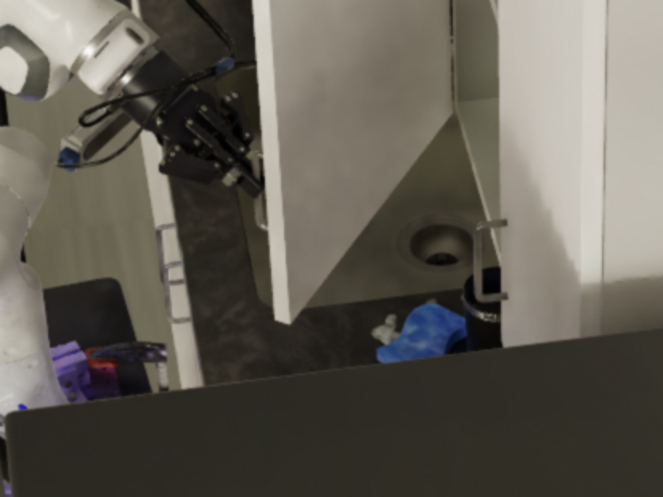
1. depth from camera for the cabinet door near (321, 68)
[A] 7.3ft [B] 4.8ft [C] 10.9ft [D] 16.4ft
C
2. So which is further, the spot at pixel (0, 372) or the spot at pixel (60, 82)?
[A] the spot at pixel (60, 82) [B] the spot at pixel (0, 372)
B
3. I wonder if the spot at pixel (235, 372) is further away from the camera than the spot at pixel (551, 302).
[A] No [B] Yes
B
